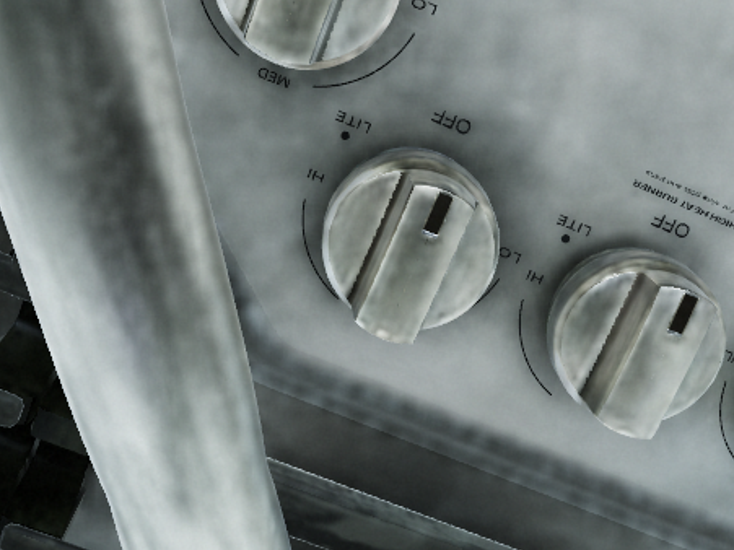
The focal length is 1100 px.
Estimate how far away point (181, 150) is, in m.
0.13
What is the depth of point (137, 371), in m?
0.14
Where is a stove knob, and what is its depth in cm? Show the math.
Pixel: (622, 301)
Edge pixels: (573, 275), (698, 399)
Apparent span = sqrt((698 - 573)^2 + (399 - 275)^2) = 176 px
Actual span ≈ 4.4 cm
Depth = focal length * actual span / apparent span = 1100 * 4.4 / 176 = 27.5 cm
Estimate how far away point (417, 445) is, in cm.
34.5
